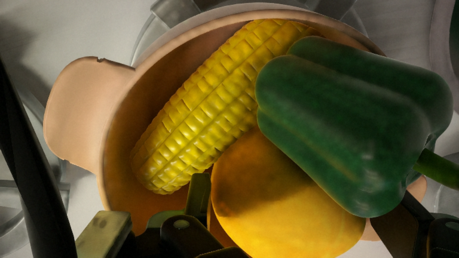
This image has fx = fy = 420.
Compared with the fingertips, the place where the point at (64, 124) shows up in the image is higher.
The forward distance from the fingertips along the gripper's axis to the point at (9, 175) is 6 cm.
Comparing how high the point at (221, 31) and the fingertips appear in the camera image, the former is higher.
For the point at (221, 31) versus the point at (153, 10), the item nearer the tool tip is the point at (221, 31).
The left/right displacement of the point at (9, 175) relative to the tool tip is 14 cm left.
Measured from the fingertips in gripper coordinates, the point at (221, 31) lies 3 cm left, 6 cm up and 2 cm forward.
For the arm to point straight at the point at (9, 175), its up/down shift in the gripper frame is 2 cm down.
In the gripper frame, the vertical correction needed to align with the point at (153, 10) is 7 cm up.
